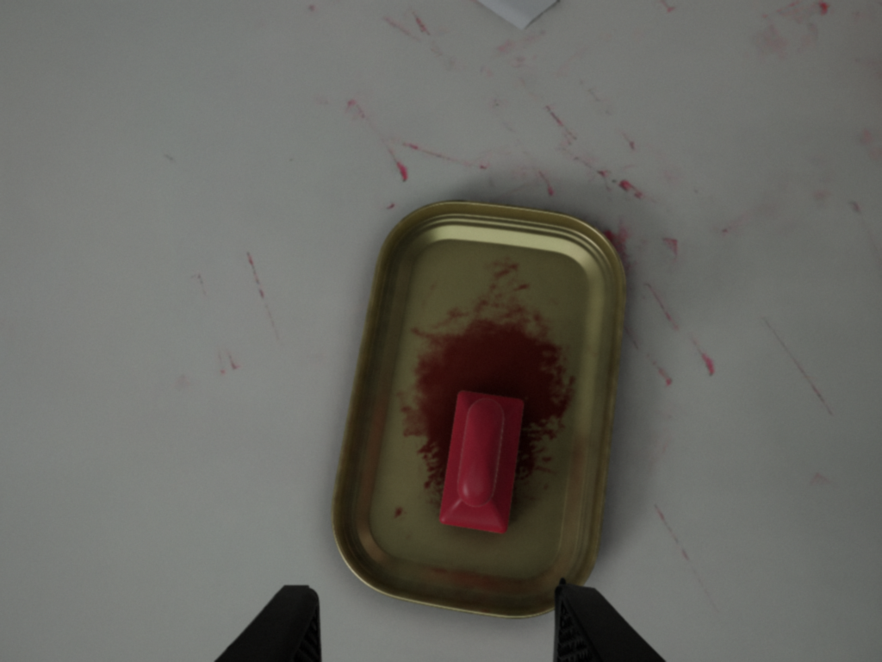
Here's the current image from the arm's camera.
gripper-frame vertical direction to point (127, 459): down
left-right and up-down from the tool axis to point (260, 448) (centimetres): left by 6.1, then down by 2.2
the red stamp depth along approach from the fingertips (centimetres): 7.8
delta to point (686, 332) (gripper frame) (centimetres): right by 8.6, then up by 1.7, then forward by 14.5
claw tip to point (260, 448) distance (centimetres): 15.2
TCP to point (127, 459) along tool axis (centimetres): 14.0
